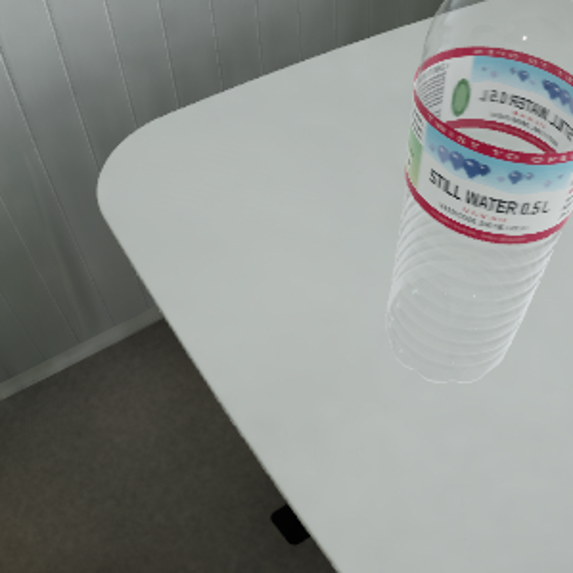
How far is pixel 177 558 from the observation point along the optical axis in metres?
0.881

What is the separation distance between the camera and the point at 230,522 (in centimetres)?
92.4

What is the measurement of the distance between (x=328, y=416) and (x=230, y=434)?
82.5 cm

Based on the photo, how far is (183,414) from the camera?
1060 mm

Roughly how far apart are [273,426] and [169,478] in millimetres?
814

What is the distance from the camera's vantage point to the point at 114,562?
87.3cm

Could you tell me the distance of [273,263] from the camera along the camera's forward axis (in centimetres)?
30.6

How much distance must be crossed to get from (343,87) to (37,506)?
0.924 metres

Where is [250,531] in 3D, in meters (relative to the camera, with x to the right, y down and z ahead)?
(-0.056, 0.426, 0.913)

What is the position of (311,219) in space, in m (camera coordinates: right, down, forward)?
(0.015, -0.039, 0.326)

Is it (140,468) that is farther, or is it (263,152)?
(140,468)

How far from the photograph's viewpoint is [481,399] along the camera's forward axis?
0.248 meters

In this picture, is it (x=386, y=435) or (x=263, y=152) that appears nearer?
(x=386, y=435)

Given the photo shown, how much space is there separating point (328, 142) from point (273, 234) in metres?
0.093

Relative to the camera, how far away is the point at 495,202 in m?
0.161

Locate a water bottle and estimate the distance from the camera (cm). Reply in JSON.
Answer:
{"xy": [483, 45], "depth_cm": 13.4}

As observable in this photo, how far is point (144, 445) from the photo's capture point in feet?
3.343

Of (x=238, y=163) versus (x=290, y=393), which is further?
(x=238, y=163)
